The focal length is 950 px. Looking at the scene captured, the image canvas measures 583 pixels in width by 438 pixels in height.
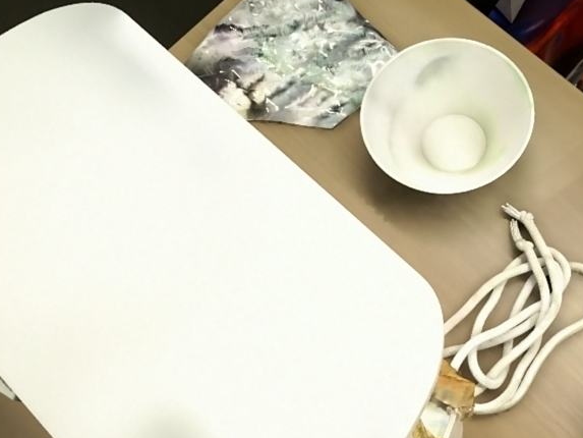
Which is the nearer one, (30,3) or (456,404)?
(456,404)

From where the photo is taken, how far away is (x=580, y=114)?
0.706 m

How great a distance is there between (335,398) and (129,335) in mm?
87

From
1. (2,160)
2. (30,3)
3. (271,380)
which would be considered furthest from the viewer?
(30,3)

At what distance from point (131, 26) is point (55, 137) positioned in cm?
6.1

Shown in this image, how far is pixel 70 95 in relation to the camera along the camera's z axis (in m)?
0.432

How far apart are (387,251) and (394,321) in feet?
0.096

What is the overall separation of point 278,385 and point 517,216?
361mm

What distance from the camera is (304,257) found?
37.9 centimetres

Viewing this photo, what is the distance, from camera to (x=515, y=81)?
2.212 ft

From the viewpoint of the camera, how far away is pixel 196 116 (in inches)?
16.33

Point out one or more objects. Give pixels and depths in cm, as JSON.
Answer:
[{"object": "white coiled cord", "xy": [502, 332], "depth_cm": 63.7}, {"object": "white appliance", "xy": [175, 267], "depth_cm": 38.9}, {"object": "white bowl", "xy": [434, 122], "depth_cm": 72.4}]

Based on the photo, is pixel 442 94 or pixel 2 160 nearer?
pixel 2 160

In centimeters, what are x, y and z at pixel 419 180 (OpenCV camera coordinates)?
(9.1, -2.7, 67.1)

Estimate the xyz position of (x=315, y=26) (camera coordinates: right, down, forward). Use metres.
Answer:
(0.020, -0.154, 0.775)

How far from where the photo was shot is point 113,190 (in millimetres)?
409

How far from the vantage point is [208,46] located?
79.6 centimetres

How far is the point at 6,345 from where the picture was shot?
15.43 inches
